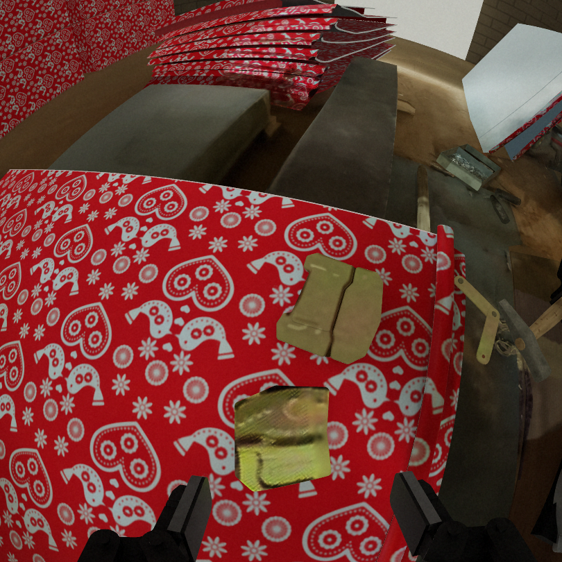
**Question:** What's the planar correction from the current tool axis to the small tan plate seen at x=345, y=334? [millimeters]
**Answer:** 35 millimeters right and 53 millimeters up

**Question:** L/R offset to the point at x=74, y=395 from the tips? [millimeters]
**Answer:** 182 millimeters left

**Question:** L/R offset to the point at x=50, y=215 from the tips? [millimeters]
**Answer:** 316 millimeters left

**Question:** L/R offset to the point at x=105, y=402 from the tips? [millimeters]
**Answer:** 148 millimeters left

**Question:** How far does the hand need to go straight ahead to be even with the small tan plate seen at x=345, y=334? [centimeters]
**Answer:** around 9.4 centimeters

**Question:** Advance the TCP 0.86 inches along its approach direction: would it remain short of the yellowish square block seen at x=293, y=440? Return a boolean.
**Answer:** true

